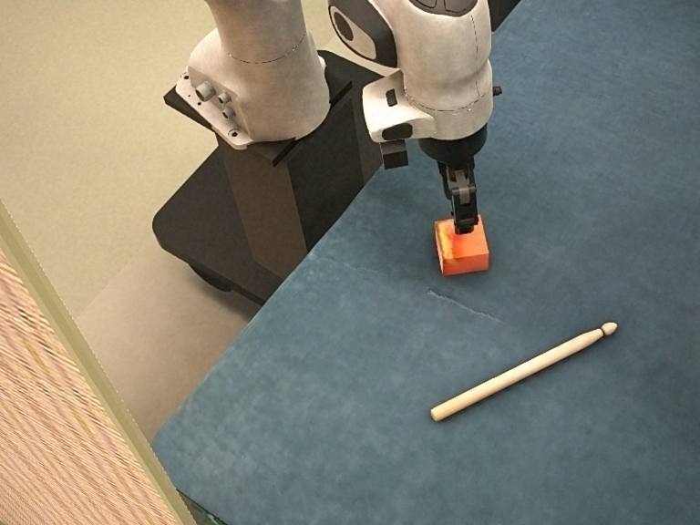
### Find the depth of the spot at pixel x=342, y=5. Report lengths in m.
1.09 m

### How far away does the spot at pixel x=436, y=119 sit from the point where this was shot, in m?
1.12 m

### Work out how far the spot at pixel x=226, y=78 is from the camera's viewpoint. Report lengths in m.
1.47 m

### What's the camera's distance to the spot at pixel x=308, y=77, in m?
1.48 m

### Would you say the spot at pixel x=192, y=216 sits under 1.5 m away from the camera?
nope

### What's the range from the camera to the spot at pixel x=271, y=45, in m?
1.39 m

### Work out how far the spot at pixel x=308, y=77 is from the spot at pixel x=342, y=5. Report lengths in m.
0.40 m

